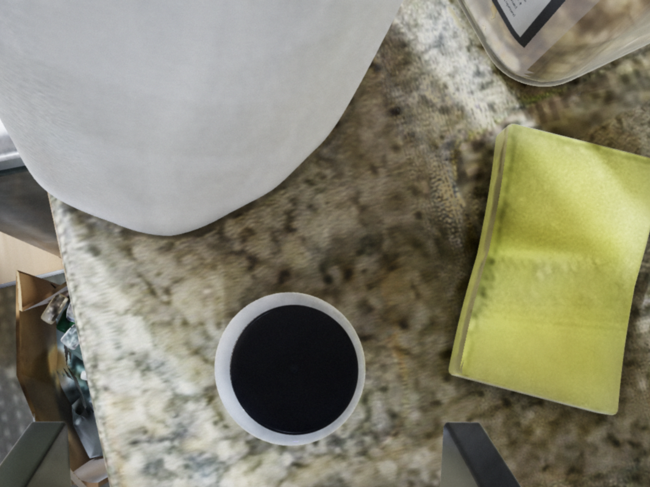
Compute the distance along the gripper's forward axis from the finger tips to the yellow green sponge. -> ~14.9 cm
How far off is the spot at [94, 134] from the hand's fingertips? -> ~11.7 cm
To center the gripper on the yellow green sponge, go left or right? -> Right
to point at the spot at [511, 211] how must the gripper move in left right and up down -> Right: 11.0 cm, up: 2.9 cm
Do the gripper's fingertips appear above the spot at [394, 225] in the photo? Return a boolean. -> False
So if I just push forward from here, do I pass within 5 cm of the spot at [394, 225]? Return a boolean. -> False
